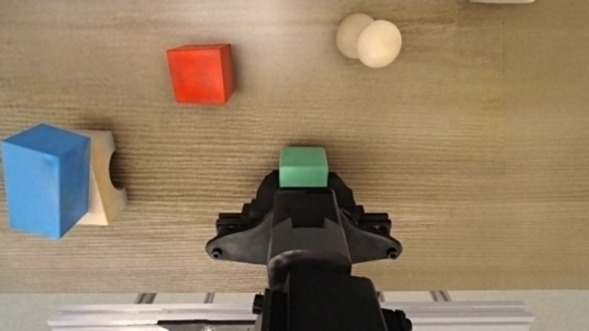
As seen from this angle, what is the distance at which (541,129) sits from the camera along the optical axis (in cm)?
20.7

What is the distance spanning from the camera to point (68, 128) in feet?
0.675

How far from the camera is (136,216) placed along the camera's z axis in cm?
24.1

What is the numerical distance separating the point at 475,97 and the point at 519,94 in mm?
29

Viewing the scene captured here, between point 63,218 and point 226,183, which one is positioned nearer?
point 63,218

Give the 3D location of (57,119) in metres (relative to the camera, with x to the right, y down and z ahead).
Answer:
(-0.163, -0.031, 0.203)

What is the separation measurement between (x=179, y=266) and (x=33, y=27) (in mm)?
203

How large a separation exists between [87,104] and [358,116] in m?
0.183

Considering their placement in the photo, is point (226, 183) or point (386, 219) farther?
point (226, 183)

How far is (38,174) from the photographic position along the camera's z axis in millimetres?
157

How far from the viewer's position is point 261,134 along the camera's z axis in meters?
0.208

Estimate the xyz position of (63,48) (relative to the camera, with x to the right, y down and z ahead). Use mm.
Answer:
(-143, -72, 182)

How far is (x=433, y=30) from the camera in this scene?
178 mm

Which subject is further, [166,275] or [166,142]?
[166,275]

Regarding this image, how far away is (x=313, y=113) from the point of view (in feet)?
0.660

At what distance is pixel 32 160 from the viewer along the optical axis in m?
0.153

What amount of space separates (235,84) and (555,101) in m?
0.215
